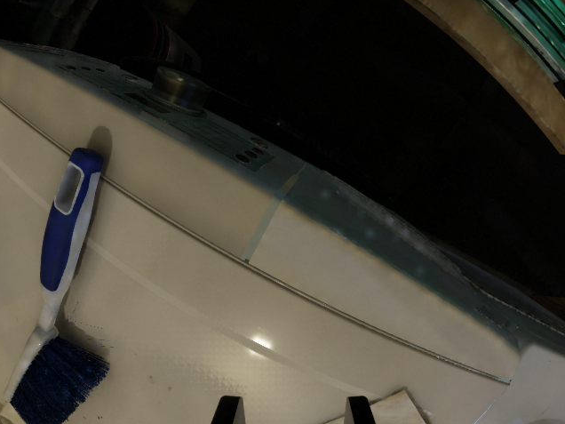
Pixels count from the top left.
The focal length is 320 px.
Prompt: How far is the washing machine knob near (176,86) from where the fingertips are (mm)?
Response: 225 mm

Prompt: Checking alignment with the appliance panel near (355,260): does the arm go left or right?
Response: right

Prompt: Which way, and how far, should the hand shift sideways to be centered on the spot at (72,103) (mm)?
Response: 151 mm to the left

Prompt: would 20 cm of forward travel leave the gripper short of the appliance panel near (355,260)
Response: no

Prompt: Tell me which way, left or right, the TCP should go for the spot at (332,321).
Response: right

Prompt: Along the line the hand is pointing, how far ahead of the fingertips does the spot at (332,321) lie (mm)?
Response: 82 mm

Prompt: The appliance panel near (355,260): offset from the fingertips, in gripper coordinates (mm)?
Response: 34 mm to the right, 35 mm up, 80 mm forward

